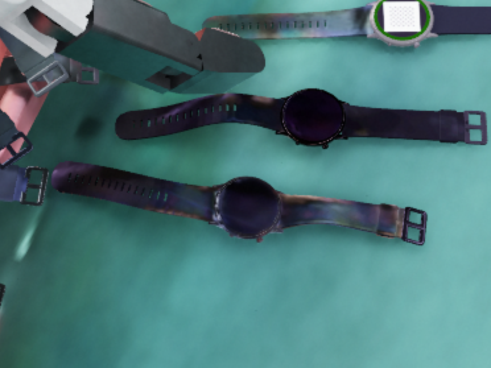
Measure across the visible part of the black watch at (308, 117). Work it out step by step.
Physical size ≈ 23.4 cm
Edge pixels: (138, 110), (486, 126)
Size in the image = sqrt((486 - 138)^2 + (126 - 110)^2) = 348 px
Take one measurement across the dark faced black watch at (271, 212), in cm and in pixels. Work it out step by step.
Physical size ≈ 25.0 cm
Edge pixels: (52, 170), (424, 242)
Size in the image = sqrt((424 - 52)^2 + (242 - 170)^2) = 379 px
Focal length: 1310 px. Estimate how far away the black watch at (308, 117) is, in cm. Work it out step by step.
Depth = focal length * physical size / size in the image = 1310 * 23.4 / 348 = 88.1 cm
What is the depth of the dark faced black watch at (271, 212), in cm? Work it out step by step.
Depth = focal length * physical size / size in the image = 1310 * 25.0 / 379 = 86.4 cm
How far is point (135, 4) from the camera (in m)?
0.721
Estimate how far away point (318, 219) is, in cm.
83.9
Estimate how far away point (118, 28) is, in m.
0.704
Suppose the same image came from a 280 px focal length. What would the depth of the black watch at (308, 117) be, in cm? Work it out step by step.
Depth = focal length * physical size / size in the image = 280 * 23.4 / 348 = 18.8 cm
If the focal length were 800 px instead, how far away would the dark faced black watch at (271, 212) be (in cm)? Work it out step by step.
Depth = focal length * physical size / size in the image = 800 * 25.0 / 379 = 52.8 cm
